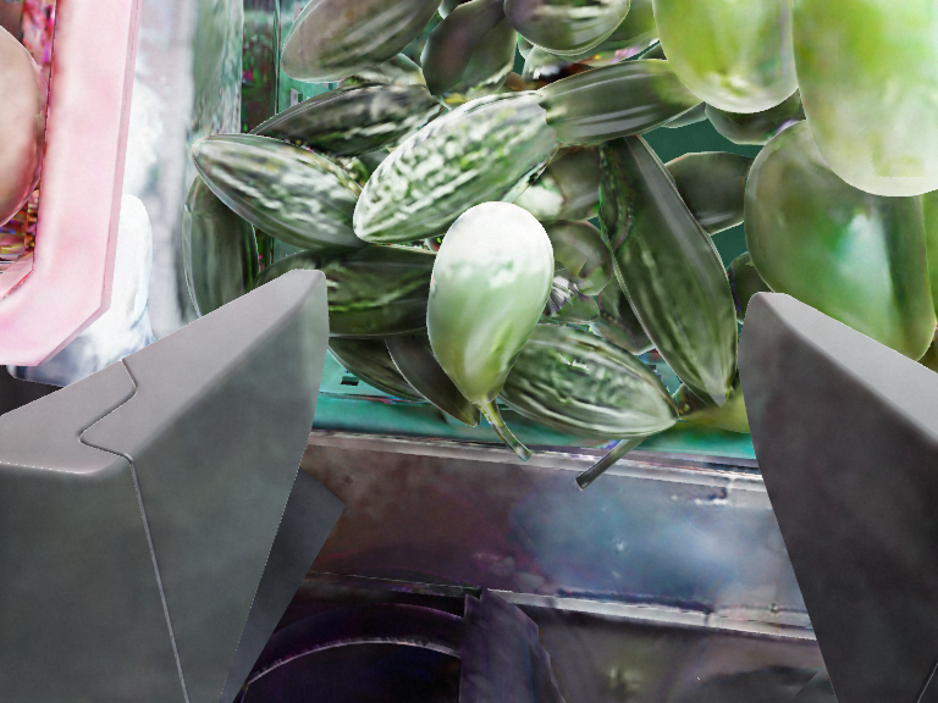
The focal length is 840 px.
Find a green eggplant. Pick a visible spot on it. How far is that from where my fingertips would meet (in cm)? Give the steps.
Where the fingertips would meet: at (534, 319), depth ≈ 11.2 cm
Green eggplant: at (498, 249), depth ≈ 25.7 cm
Forward = object depth - fingertip depth = 25.7 - 11.2 = 14.5 cm
Right of the fingertips ≈ 0.1 cm
Down from the fingertips ≈ -2.7 cm
Total distance = sqrt(forward^2 + right^2 + down^2) = sqrt(14.5^2 + 0.1^2 + (-2.7)^2) = 14.7 cm
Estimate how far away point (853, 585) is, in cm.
8.2
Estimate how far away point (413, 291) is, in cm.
28.8
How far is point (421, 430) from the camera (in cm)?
33.1
